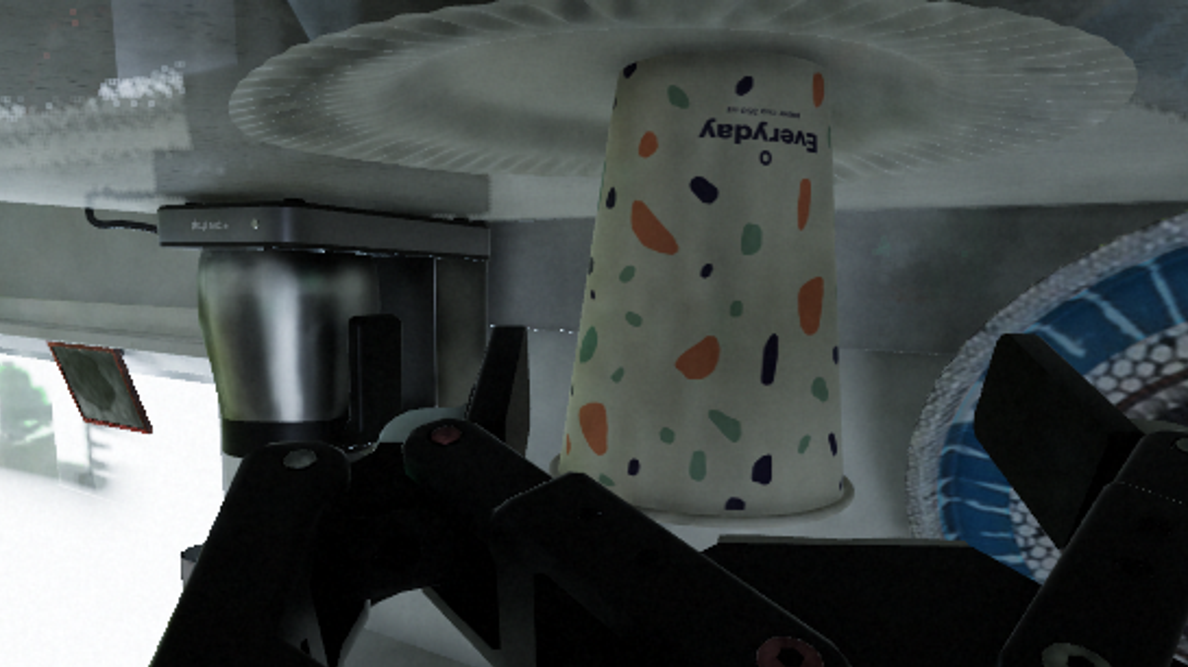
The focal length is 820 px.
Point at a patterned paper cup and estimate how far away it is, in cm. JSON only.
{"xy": [718, 269], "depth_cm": 19.9}
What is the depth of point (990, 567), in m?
0.094
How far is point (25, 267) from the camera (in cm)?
141.3
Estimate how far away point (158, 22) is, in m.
0.191
